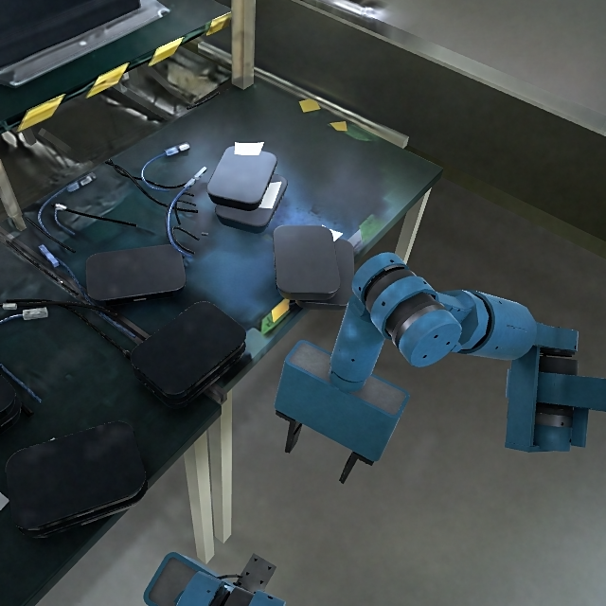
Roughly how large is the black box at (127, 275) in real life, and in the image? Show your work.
True size: about 16.5 cm
Edge pixels: (86, 281), (184, 269)
Size in the image = sqrt((184 - 86)^2 + (281 - 269)^2) = 99 px
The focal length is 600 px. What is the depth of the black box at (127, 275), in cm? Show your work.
Distance = focal length * true size / size in the image = 600 * 16.5 / 99 = 100.0 cm
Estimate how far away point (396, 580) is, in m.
1.521
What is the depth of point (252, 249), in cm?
114.1
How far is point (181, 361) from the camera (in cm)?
89.9
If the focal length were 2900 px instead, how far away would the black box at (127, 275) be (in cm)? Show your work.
Distance = focal length * true size / size in the image = 2900 * 16.5 / 99 = 483.3 cm
